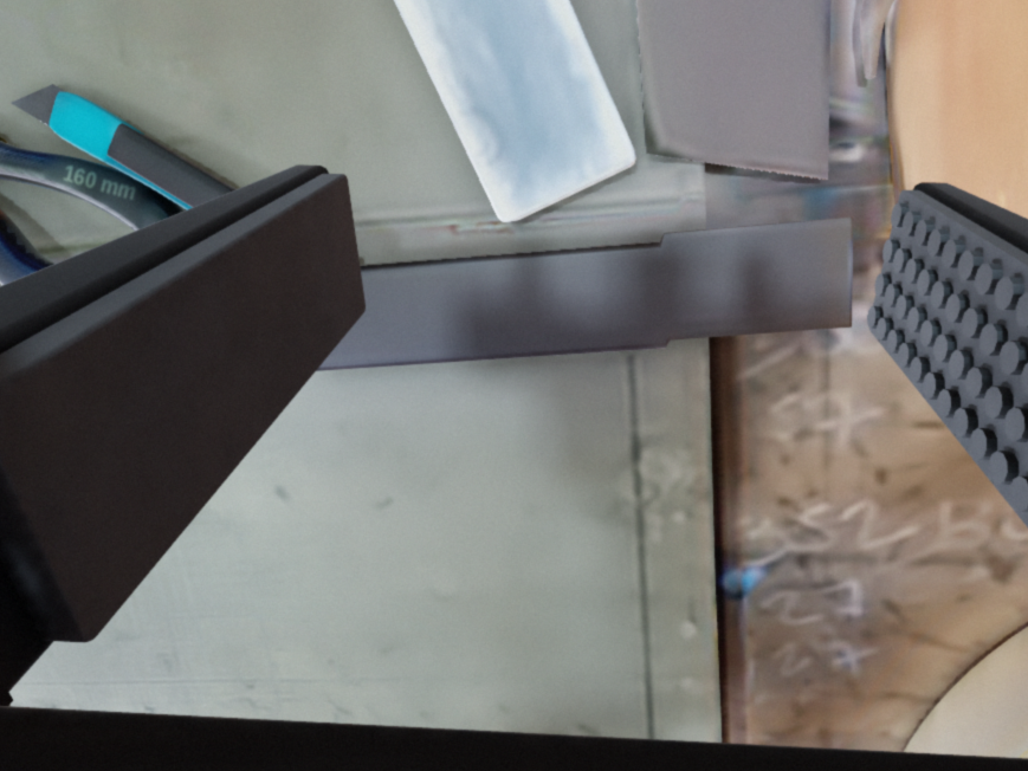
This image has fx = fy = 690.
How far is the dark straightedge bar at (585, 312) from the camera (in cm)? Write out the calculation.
Physical size ≈ 4.5 cm
Opposite edges: (580, 247), (589, 353)
Apparent size = sqrt((589 - 580)^2 + (353 - 247)^2) = 106 px
Depth = focal length * physical size / apparent size = 690 * 4.5 / 106 = 29.3 cm
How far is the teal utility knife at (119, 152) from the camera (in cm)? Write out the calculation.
Physical size ≈ 2.0 cm
Opposite edges: (111, 166), (135, 127)
Apparent size = sqrt((135 - 111)^2 + (166 - 127)^2) = 46 px
Depth = focal length * physical size / apparent size = 690 * 2.0 / 46 = 30.0 cm
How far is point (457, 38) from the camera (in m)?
0.256
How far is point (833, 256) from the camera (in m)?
0.280
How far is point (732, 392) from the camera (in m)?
0.335
